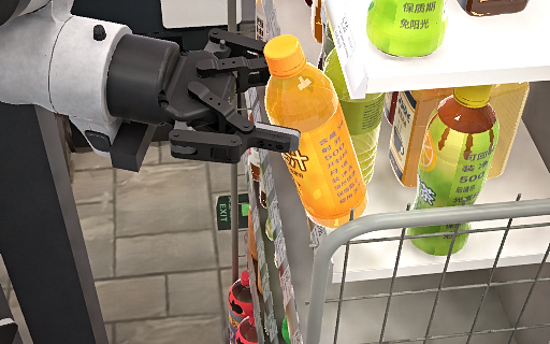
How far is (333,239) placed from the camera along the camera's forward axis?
0.736 meters

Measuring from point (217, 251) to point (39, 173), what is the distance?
39.22 inches

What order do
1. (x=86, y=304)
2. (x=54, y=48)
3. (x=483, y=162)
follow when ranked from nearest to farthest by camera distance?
(x=54, y=48)
(x=483, y=162)
(x=86, y=304)

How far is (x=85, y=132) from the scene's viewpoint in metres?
0.737

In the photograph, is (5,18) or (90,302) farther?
(90,302)

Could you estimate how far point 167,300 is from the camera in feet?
7.532

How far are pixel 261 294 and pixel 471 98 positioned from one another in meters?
1.100

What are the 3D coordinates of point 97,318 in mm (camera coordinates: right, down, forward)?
(-433, 357, 1968)

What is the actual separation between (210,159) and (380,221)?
0.547ft

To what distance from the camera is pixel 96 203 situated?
100.16 inches

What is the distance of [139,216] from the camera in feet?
8.236

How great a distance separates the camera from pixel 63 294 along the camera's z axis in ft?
5.770

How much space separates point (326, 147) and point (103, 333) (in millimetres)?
1523

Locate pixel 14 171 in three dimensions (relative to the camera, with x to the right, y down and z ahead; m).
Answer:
(-0.476, -0.001, 1.478)

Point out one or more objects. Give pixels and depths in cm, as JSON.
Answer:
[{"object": "orange bottle", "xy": [314, 169], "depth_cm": 70.8}]

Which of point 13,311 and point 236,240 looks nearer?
point 236,240

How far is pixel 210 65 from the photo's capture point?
70.3 cm

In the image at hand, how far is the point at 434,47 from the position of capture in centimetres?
63.6
